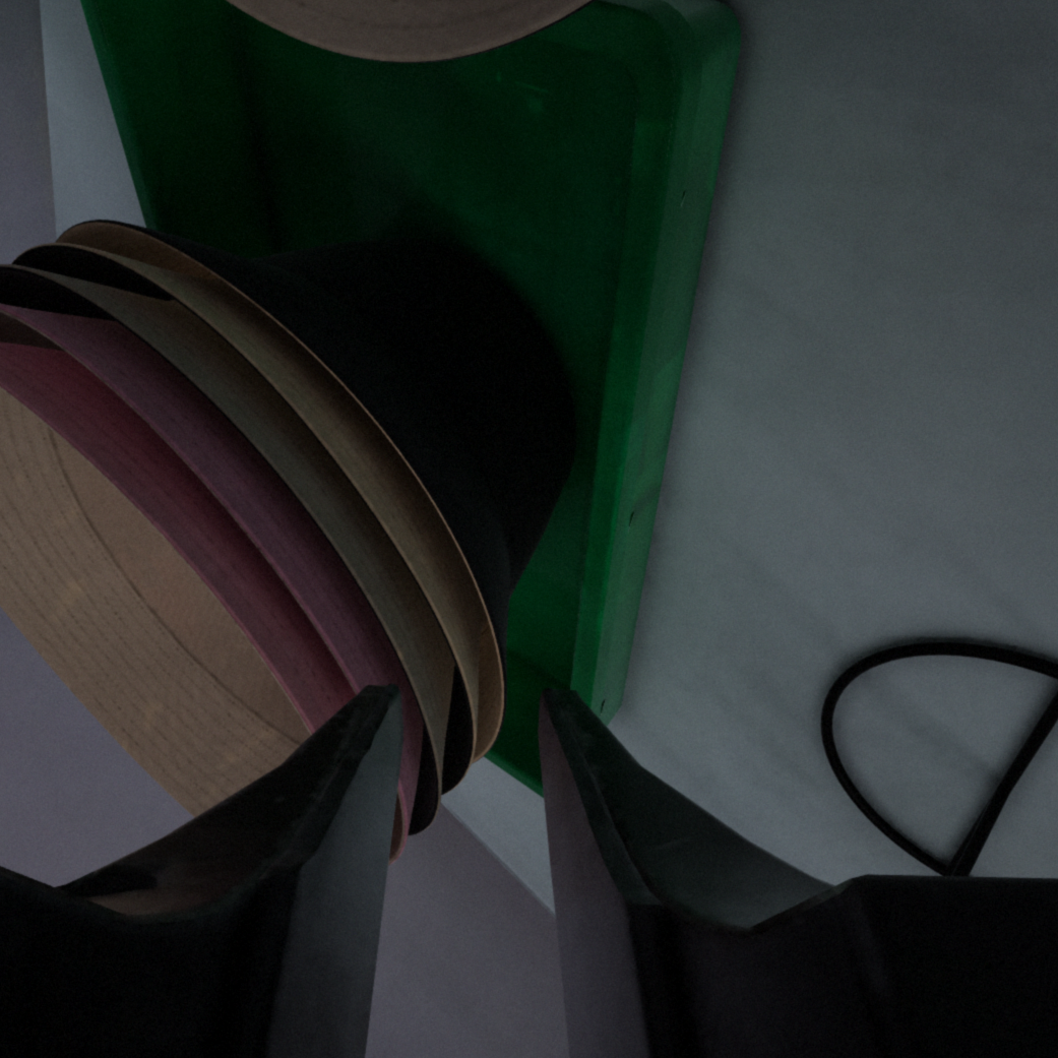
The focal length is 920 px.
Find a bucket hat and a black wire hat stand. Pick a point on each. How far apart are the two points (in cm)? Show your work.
Bucket hat: at (442, 365), depth ≈ 31.7 cm
Black wire hat stand: at (1029, 662), depth ≈ 31.8 cm
Difference in the image plane ≈ 22.6 cm
Depth difference = 31.8 − 31.7 = 0.1 cm
Straight-line distance = √(difference in the image plane² + depth difference²) = √(22.6² + 0.1²) = 22.6 cm
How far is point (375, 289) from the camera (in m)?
0.325
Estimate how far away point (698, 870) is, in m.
0.076
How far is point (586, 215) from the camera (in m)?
0.327
